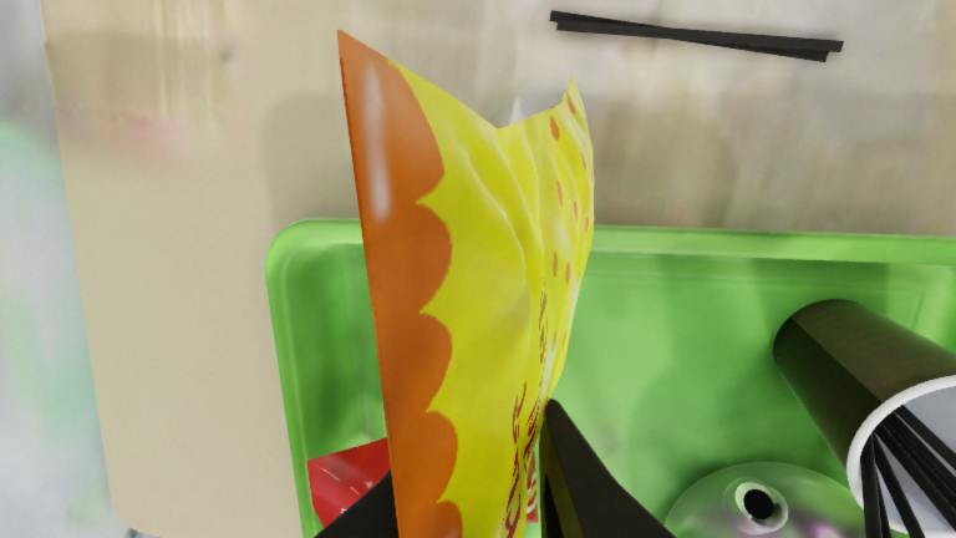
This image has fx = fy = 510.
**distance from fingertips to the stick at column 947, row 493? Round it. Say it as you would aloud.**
Twenty centimetres.

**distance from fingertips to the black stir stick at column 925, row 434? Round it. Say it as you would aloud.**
Twenty centimetres.

